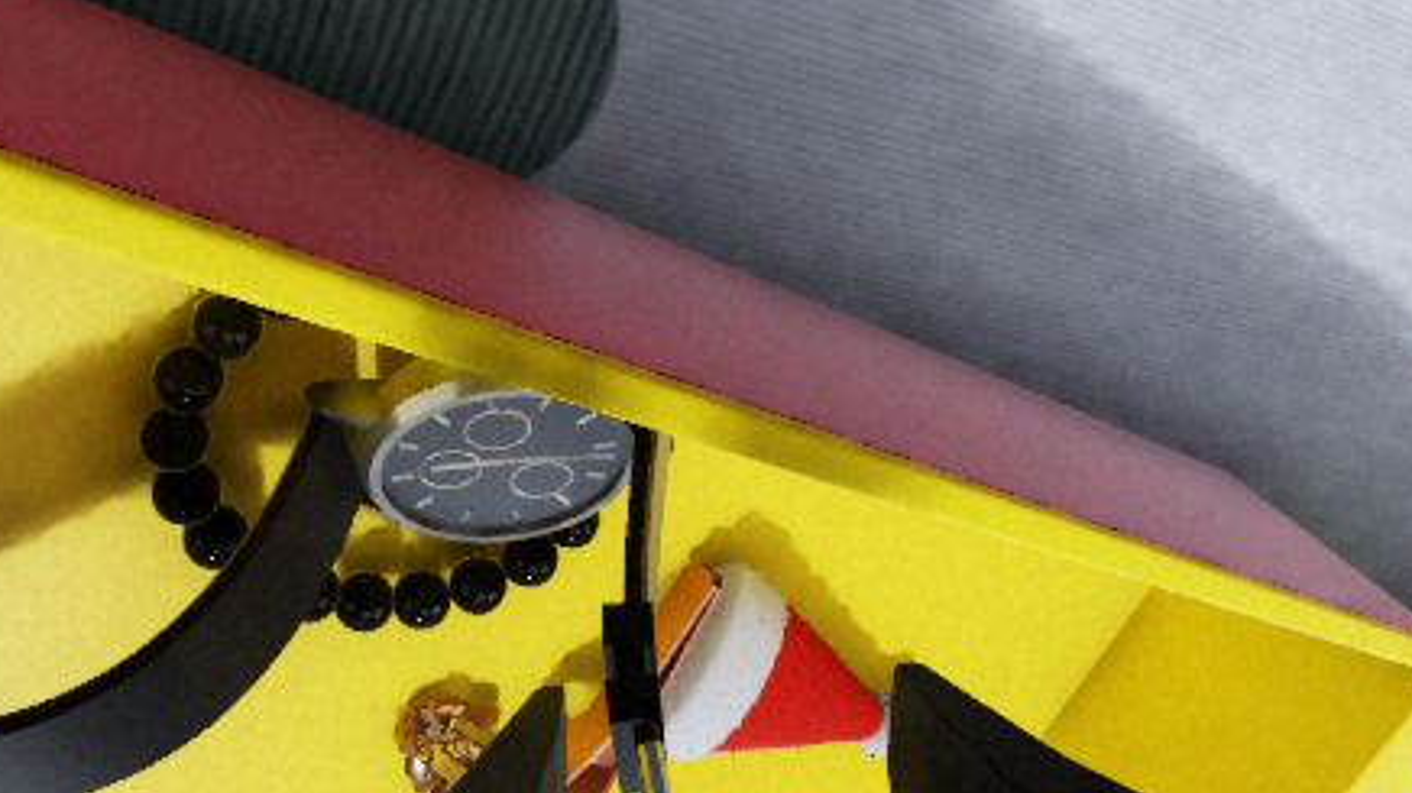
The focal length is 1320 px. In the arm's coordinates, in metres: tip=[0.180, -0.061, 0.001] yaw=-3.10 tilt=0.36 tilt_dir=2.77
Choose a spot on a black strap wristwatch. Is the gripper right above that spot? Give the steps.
Black strap wristwatch: pixel (497, 470)
Where the gripper would land: (650, 582)
Gap right in the image: about -0.012 m
Gap up in the image: about 0.001 m
Image right, in the arm's axes = (cos(yaw), sin(yaw)) = (cos(-3.10), sin(-3.10)) = (-0.999, -0.042)
Image up, in the arm's axes = (-sin(yaw), cos(yaw)) = (0.042, -0.999)
Move = gap right * image right + gap up * image up = -0.012 * (-0.999, -0.042) + 0.001 * (0.042, -0.999) = (0.012, 0.000) m
New position = tip + move = (0.180, -0.061) + (0.012, 0.000) = (0.192, -0.061) m
Distance to move = sqrt(0.012^2 + 0.000^2) = 0.012 m
Lined up (within 0.02 m)? 0.012 < 0.02, so yes
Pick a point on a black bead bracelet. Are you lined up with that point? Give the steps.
Black bead bracelet: pixel (215, 341)
Where the gripper would land: (650, 582)
Gap right in the image: about -0.046 m
Gap up in the image: about 0.026 m
Image right, in the arm's axes = (cos(yaw), sin(yaw)) = (cos(-3.10), sin(-3.10)) = (-0.999, -0.042)
Image up, in the arm's axes = (-sin(yaw), cos(yaw)) = (0.042, -0.999)
Move = gap right * image right + gap up * image up = -0.046 * (-0.999, -0.042) + 0.026 * (0.042, -0.999) = (0.047, -0.024) m
New position = tip + move = (0.180, -0.061) + (0.047, -0.024) = (0.227, -0.085) m
Distance to move = sqrt(0.047^2 + (-0.024)^2) = 0.053 m
Lined up (within 0.02 m)? 0.053 >= 0.02, so no
